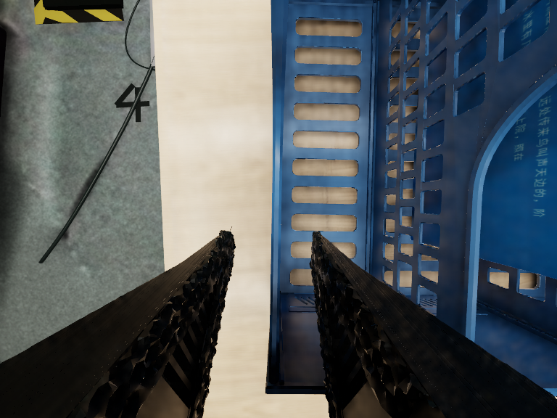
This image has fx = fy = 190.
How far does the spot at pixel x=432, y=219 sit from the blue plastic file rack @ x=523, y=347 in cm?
8.9
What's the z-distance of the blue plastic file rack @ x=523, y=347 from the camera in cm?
10.6
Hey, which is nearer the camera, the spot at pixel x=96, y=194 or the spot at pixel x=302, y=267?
spot at pixel x=302, y=267
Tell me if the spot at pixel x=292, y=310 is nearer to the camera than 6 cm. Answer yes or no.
no
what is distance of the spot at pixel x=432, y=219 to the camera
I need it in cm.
10.1
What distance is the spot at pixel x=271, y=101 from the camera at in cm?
17.0
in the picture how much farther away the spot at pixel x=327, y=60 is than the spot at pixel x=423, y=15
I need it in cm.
6.0
